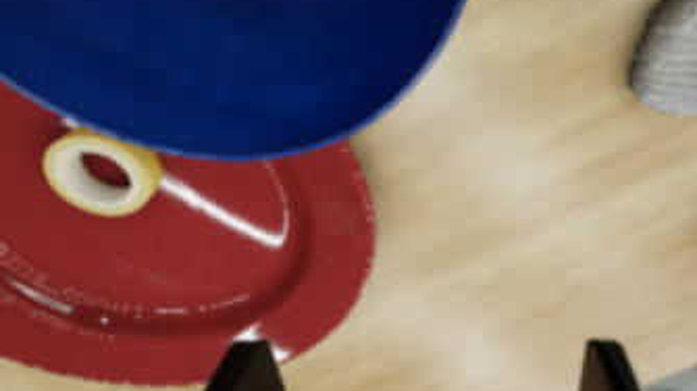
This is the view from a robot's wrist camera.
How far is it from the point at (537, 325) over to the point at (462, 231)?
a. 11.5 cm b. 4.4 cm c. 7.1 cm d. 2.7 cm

a. 11.5 cm

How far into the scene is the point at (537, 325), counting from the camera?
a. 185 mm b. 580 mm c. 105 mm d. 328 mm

d. 328 mm

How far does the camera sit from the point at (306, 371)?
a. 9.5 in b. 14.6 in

b. 14.6 in

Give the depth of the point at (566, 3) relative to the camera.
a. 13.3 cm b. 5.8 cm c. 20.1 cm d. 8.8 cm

c. 20.1 cm

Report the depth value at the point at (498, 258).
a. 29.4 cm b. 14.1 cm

a. 29.4 cm

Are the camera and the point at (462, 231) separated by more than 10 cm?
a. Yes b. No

a. Yes

